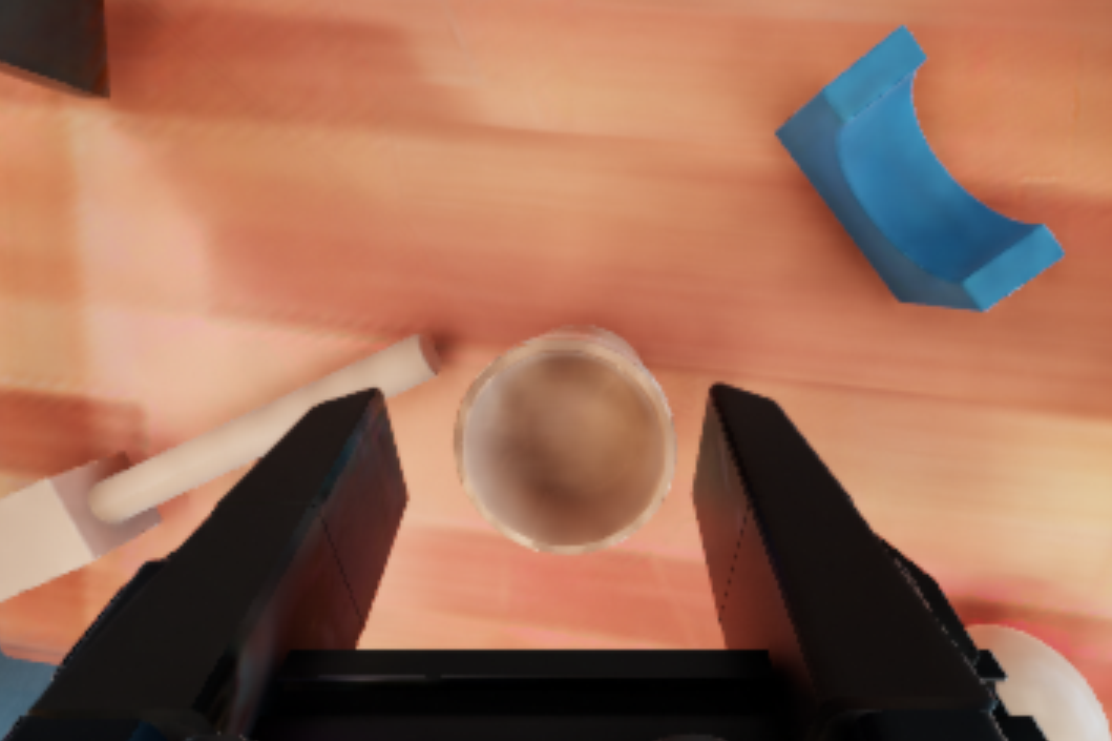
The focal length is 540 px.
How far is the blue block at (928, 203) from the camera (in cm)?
11.4
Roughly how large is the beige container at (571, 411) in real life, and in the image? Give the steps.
Actual size ≈ 4.6 cm
Edge pixels: (466, 494), (664, 396)
Size in pixels = √((664 − 466)² + (494 − 396)²) = 221 px
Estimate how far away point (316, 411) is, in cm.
7.9
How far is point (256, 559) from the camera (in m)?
0.06
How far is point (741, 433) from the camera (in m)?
0.07
